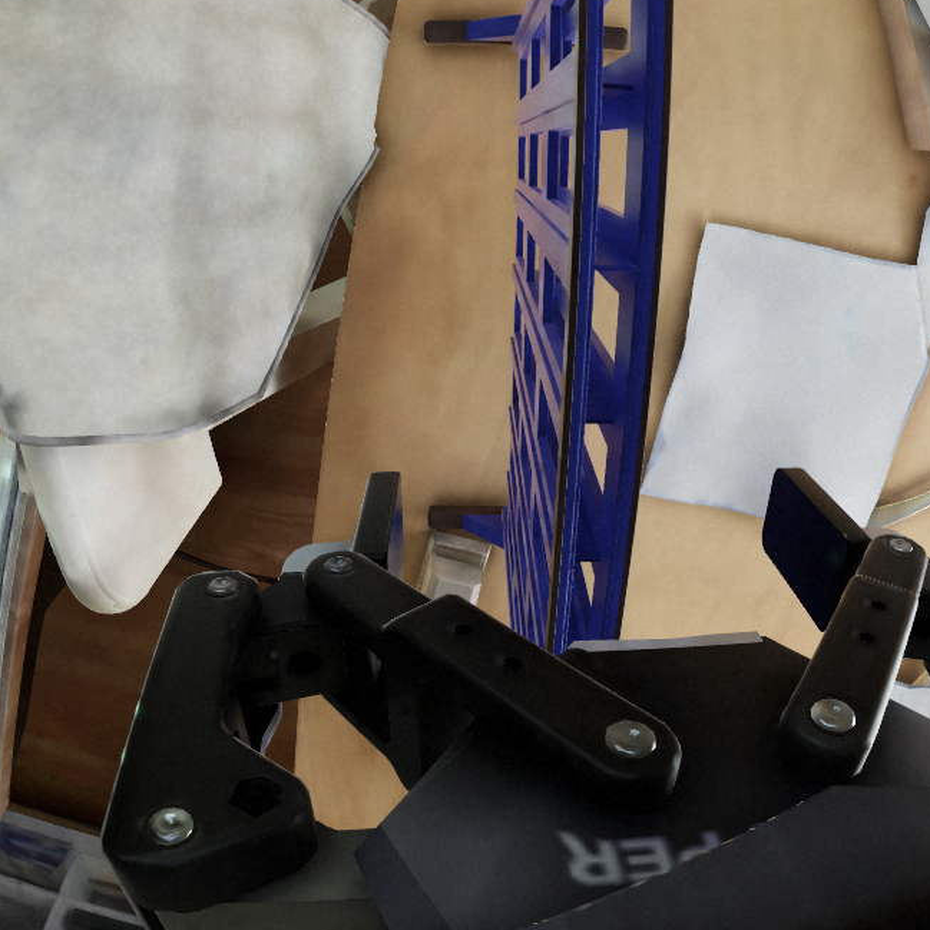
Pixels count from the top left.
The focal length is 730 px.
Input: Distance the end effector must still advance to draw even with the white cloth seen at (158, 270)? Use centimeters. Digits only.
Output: 9
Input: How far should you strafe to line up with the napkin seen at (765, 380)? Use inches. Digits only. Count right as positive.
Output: 6
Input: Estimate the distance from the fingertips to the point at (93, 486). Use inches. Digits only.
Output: 7
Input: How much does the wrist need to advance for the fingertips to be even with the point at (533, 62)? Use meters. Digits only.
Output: 0.10
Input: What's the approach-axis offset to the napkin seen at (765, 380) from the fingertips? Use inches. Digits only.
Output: 8
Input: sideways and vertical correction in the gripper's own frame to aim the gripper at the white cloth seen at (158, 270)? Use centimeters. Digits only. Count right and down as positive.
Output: (-13, -4)
